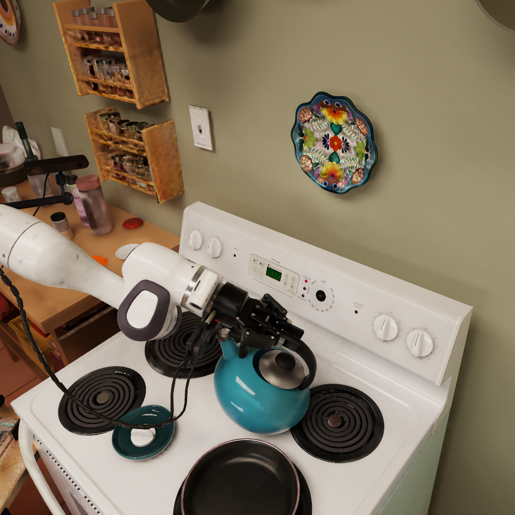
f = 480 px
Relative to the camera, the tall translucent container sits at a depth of one hundred sixty-three centimetres.
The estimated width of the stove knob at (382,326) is five centimetres.
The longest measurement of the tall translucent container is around twenty-two centimetres.
